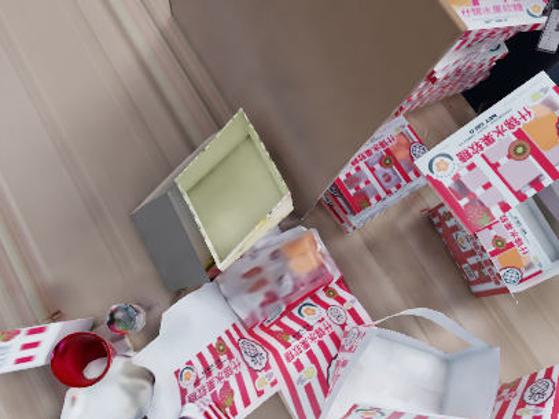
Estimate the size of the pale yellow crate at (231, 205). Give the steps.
Real span ~ 19.5 cm
Edges: (206, 145), (259, 239)
Span in pixels = sqrt((259 - 206)**2 + (239 - 145)**2) = 108 px
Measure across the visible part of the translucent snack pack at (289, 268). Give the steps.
Real span ~ 23.2 cm
Edges: (228, 304), (325, 248)
Span in pixels = sqrt((325 - 228)**2 + (304 - 248)**2) = 112 px
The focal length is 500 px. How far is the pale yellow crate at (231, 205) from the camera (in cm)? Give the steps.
Depth = focal length * real span / span in pixels = 500 * 19.5 / 108 = 90.3 cm
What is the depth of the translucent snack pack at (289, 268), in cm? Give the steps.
Depth = focal length * real span / span in pixels = 500 * 23.2 / 112 = 103.6 cm
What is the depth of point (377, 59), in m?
0.489
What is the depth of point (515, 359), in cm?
102.4
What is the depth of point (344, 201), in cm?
102.9
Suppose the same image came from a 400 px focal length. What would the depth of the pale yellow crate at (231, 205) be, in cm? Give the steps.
Depth = focal length * real span / span in pixels = 400 * 19.5 / 108 = 72.2 cm
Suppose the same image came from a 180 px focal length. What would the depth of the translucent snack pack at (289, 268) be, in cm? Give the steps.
Depth = focal length * real span / span in pixels = 180 * 23.2 / 112 = 37.3 cm
